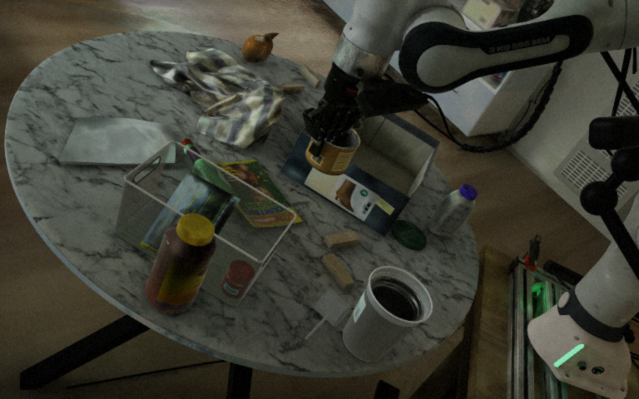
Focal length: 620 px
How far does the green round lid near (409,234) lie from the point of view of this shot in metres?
1.38 m
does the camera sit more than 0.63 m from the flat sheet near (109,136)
Yes
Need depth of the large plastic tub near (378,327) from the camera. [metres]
1.00 m
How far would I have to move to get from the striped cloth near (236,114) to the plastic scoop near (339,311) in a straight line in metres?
0.56 m
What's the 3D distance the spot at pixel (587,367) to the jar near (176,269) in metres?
0.83 m
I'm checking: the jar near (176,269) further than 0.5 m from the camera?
Yes
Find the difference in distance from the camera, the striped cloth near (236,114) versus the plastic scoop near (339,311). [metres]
0.34 m
